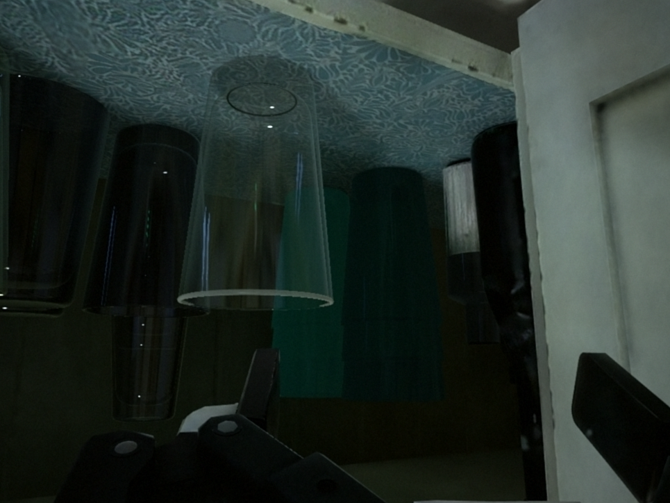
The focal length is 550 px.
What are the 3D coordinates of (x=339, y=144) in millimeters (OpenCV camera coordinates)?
(4, -86, 439)

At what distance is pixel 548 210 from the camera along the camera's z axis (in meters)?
0.285

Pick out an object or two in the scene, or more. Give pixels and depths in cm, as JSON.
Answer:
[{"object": "clear glass", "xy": [262, 134], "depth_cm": 29.5}]

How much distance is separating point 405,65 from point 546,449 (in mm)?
230

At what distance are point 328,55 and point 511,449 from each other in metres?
0.563

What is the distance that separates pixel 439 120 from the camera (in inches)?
15.62

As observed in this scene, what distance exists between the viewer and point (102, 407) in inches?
18.93

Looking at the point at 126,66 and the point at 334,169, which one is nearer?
the point at 126,66

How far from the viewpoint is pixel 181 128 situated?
1.342 feet

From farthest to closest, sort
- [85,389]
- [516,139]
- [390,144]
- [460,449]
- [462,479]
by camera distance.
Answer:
1. [460,449]
2. [462,479]
3. [85,389]
4. [390,144]
5. [516,139]

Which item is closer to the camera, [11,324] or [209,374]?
[11,324]

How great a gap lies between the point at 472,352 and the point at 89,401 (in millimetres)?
449

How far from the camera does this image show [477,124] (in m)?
0.403

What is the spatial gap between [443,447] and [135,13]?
1.852ft

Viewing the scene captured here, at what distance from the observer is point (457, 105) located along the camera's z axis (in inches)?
14.70

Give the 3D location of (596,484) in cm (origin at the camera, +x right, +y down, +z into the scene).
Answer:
(11.7, 10.4, 24.8)

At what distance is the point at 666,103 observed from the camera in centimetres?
23.8

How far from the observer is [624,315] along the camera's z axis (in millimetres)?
248
